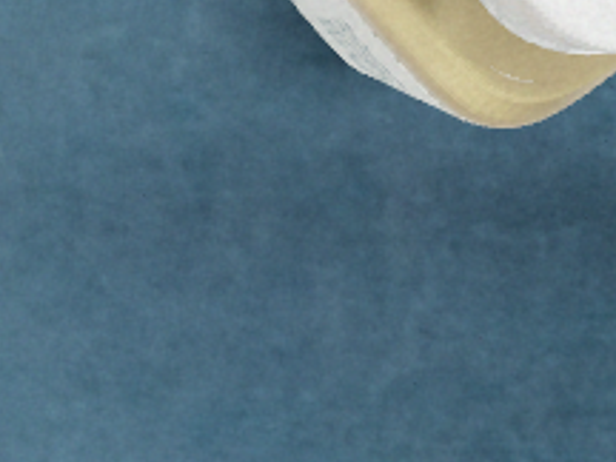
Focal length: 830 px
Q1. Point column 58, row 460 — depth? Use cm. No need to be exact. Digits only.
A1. 31

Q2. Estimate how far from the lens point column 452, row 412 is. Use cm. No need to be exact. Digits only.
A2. 33

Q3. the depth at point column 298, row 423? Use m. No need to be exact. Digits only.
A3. 0.32

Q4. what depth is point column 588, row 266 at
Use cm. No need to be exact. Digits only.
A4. 32

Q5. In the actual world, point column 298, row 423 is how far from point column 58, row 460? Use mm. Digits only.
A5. 91

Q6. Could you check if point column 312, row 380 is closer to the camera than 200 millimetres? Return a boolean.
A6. false

